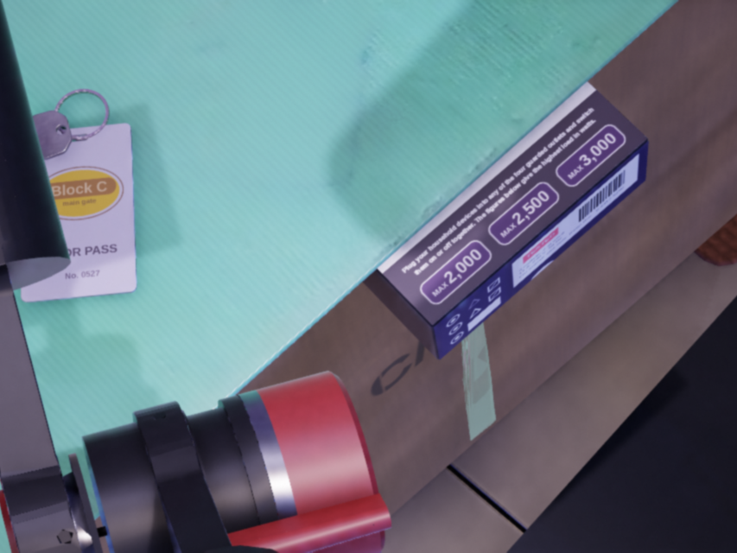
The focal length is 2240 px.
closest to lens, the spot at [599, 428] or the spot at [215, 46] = The spot at [215, 46].
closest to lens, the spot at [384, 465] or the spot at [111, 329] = The spot at [111, 329].
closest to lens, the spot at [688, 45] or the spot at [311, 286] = The spot at [311, 286].
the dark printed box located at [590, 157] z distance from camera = 104 centimetres.
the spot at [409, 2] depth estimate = 108 centimetres.
